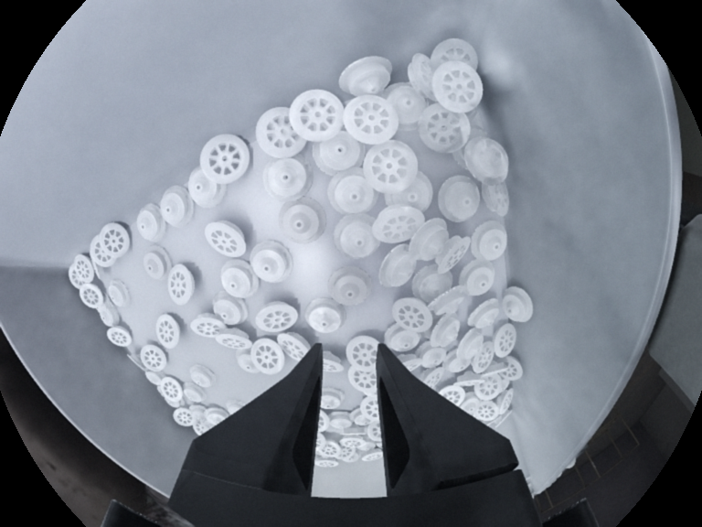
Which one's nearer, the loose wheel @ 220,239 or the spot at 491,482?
The spot at 491,482
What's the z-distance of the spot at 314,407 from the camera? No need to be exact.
0.09 m
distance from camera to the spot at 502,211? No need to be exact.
0.13 m
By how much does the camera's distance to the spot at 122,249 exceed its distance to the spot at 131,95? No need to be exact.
0.08 m
